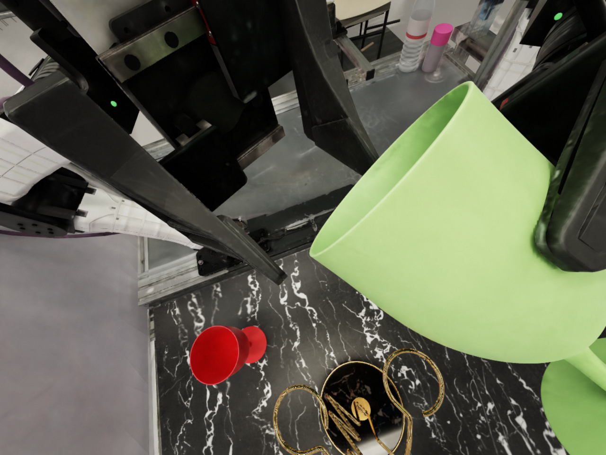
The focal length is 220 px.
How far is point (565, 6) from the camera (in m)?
0.151
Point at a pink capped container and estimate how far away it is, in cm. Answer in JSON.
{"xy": [442, 30], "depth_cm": 66.1}
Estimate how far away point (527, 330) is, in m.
0.062
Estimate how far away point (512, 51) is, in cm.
34.7
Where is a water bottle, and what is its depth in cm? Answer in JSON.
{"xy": [426, 7], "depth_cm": 61.5}
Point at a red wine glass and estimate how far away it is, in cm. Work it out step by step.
Location: (208, 359)
Edges: (212, 326), (238, 370)
Size in pixels = √((238 − 212)² + (370 − 326)²) = 51 px
Actual size ≈ 8.3 cm
Distance = focal length × actual size / size in pixels = 220 × 8.3 / 51 = 35.8 cm
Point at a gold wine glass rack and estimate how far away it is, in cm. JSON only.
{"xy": [369, 424], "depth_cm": 40.6}
